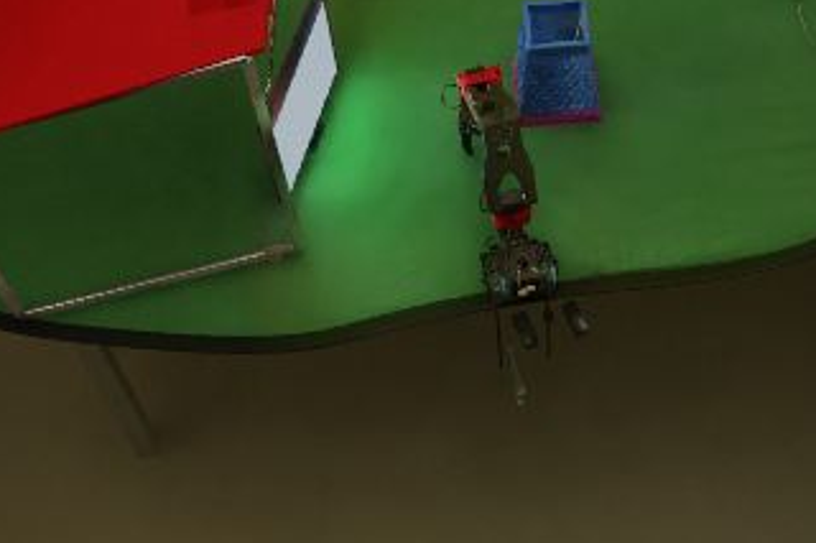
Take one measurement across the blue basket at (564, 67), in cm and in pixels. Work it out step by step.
True span: about 19.3 cm
Edge pixels: (545, 0), (561, 124)
Span in pixels = sqrt((561 - 545)^2 + (124 - 0)^2) = 125 px
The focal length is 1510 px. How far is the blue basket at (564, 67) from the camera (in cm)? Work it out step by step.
Distance = focal length * true span / span in pixels = 1510 * 19.3 / 125 = 233.1 cm
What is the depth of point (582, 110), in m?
2.27
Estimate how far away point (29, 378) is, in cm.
299.3
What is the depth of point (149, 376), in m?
2.96
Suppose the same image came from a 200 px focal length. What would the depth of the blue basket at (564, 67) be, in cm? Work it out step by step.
Distance = focal length * true span / span in pixels = 200 * 19.3 / 125 = 30.9 cm
